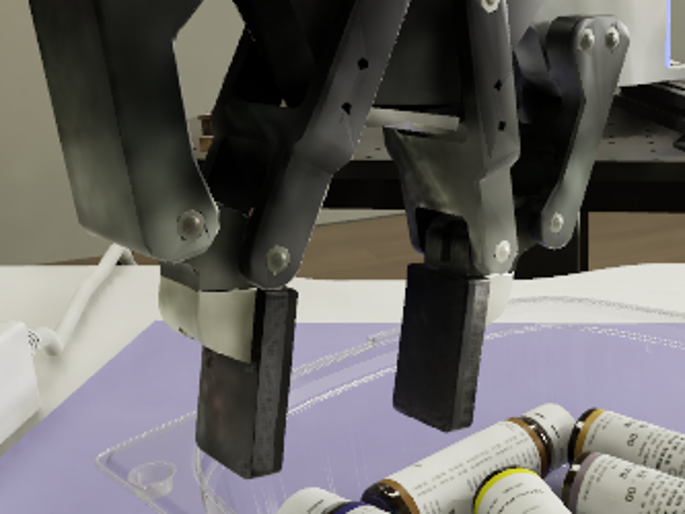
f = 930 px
How far away does the power cable @ (52, 344) sit from the point where this was shot?
46.0cm.
Judge whether point (173, 107) lies more than 7cm away from the camera.
Yes.
how far away is point (537, 231) from the camera in this shot
21.9cm.
What distance separates point (420, 50) from the camera?
18.8cm.
Can you tell how far point (38, 295) is from the camera?
56.6cm.
I want to know how far point (93, 42) is from the camera.
14.9cm.
